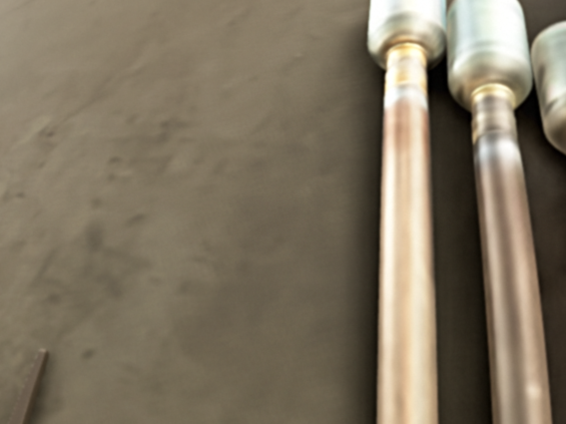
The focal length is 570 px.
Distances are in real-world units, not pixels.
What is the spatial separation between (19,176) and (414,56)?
0.15 metres

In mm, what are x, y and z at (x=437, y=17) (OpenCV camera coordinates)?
(48, -66, 178)

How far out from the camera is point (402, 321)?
0.401 ft

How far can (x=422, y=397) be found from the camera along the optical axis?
0.11 meters

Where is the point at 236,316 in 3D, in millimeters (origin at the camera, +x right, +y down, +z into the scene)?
(-13, 28, 154)

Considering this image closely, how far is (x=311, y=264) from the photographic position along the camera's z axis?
0.16 m

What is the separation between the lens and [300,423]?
13.3 centimetres

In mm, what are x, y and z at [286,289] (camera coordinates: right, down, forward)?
(1, 21, 156)

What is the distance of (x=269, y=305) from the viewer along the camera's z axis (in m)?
0.15

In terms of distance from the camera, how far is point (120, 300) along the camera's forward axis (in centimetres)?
16.6

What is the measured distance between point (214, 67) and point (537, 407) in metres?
0.17

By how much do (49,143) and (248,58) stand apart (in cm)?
8.4

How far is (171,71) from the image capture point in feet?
0.73

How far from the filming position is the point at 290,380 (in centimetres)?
14.0

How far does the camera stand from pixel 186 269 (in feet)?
0.55

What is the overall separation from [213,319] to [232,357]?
1.3 centimetres
